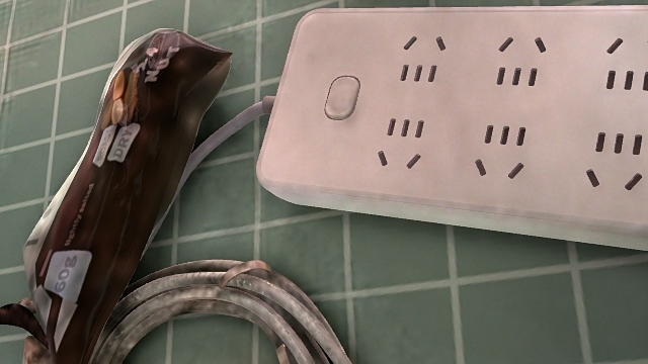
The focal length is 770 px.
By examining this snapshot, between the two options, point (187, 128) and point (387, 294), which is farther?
point (187, 128)

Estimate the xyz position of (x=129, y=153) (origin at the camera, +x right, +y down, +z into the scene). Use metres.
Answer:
(-0.095, -0.014, 0.376)

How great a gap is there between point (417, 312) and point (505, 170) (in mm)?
73

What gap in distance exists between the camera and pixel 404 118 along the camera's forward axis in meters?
0.321

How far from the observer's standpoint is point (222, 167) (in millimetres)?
394

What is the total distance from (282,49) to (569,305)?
0.196 meters

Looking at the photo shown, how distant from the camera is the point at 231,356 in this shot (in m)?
0.355

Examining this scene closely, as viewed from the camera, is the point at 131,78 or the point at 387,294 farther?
the point at 131,78

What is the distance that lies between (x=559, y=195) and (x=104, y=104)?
0.245 meters

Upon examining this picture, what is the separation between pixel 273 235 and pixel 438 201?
9.6cm

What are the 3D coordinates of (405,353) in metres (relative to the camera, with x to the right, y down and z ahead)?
(0.034, 0.071, 0.320)

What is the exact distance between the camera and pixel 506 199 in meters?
0.291

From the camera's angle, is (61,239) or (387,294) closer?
(387,294)

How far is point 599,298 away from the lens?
29.4 cm

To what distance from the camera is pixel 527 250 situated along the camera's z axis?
312 millimetres

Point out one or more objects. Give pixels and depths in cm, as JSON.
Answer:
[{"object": "brown snack bag", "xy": [165, 81], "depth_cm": 38.0}, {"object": "white power strip", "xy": [362, 127], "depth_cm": 32.9}, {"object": "power strip cable", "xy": [245, 115], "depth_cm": 38.5}]

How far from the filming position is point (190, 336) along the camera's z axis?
0.368 meters

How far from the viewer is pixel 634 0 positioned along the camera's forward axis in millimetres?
328
